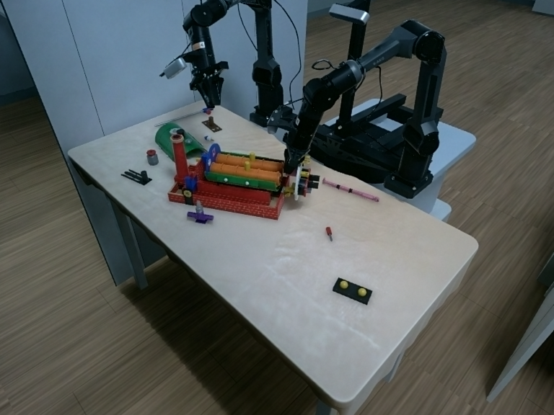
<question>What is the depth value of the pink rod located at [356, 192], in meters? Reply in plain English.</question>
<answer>It's about 1.169m away.</answer>
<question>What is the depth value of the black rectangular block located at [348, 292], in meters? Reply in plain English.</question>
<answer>It's about 0.887m away.</answer>
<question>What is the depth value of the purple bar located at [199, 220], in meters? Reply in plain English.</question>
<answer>It's about 1.077m away.</answer>
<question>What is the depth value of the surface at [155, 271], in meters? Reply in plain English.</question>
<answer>It's about 1.893m away.</answer>
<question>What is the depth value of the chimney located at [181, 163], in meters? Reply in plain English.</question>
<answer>It's about 1.121m away.</answer>
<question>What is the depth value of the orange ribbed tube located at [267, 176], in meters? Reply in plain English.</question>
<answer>It's about 1.048m away.</answer>
